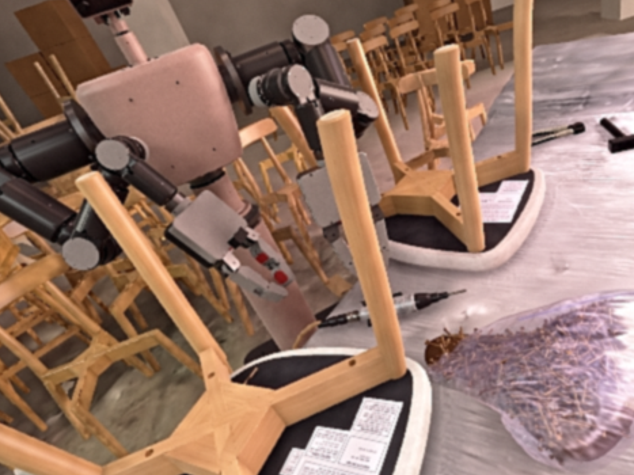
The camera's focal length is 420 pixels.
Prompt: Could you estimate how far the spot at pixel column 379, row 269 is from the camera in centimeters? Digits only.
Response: 56.4

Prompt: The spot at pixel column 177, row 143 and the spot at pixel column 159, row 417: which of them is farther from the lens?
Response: spot at pixel column 159, row 417

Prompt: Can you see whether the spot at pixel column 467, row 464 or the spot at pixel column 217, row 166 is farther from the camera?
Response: spot at pixel column 217, row 166

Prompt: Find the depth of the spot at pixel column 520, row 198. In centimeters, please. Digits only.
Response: 96.7

